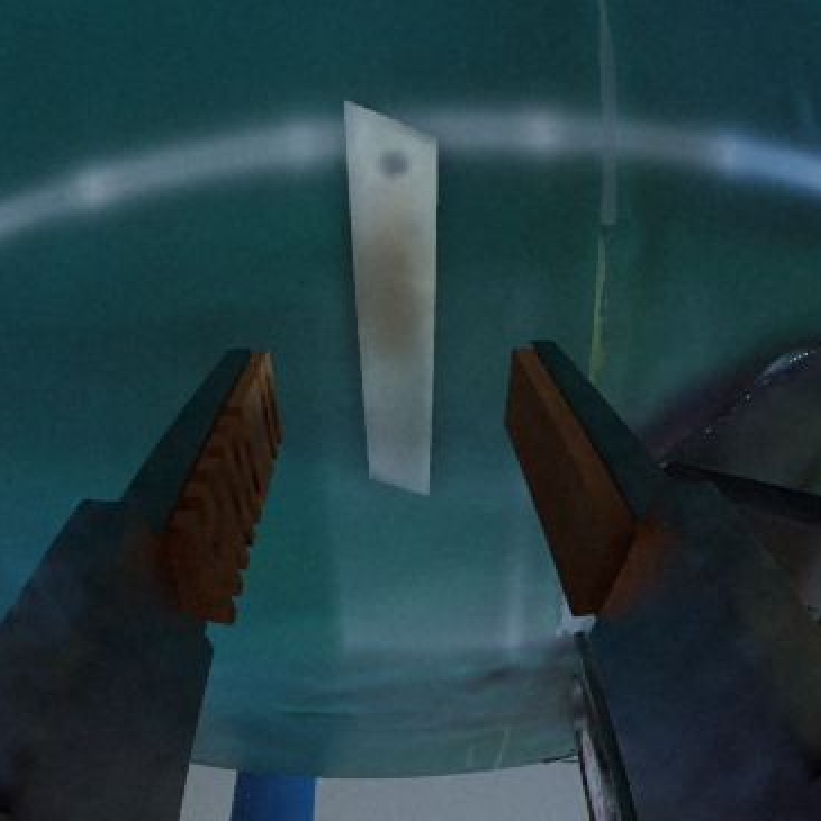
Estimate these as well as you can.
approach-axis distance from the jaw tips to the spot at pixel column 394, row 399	3.5 centimetres
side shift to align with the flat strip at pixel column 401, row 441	Right 0.3 centimetres
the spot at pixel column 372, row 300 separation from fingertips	3.5 centimetres
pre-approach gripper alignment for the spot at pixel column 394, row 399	Right 0.1 centimetres, down 2.3 centimetres
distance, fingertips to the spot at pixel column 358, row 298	3.6 centimetres
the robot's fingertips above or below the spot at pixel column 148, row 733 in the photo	Above
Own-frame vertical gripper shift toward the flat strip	Down
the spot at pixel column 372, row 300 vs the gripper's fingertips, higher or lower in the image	Higher
